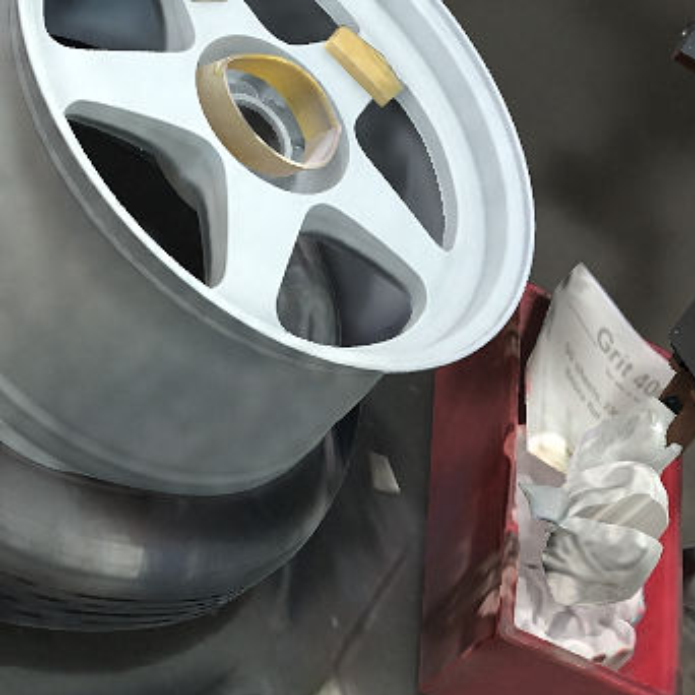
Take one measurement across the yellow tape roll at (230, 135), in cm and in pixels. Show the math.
True span ≈ 10.2 cm
Edges: (248, 55), (291, 174)
Span in the image = sqrt((291 - 248)^2 + (174 - 55)^2) = 127 px
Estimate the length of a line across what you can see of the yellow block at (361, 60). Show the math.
True span ≈ 7.2 cm
Edges: (334, 32), (395, 94)
Span in the image = sqrt((395 - 334)^2 + (94 - 32)^2) = 87 px
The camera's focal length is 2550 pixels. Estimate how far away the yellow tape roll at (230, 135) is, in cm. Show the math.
Depth = focal length * true span / span in the image = 2550 * 10.2 / 127 = 204.8 cm
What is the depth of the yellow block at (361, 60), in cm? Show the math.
Depth = focal length * true span / span in the image = 2550 * 7.2 / 87 = 211.0 cm
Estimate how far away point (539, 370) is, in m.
2.483
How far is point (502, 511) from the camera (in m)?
2.338
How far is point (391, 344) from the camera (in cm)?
201.6
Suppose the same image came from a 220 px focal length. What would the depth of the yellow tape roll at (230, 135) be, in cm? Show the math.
Depth = focal length * true span / span in the image = 220 * 10.2 / 127 = 17.7 cm
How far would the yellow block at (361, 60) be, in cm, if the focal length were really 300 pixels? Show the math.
Depth = focal length * true span / span in the image = 300 * 7.2 / 87 = 24.8 cm
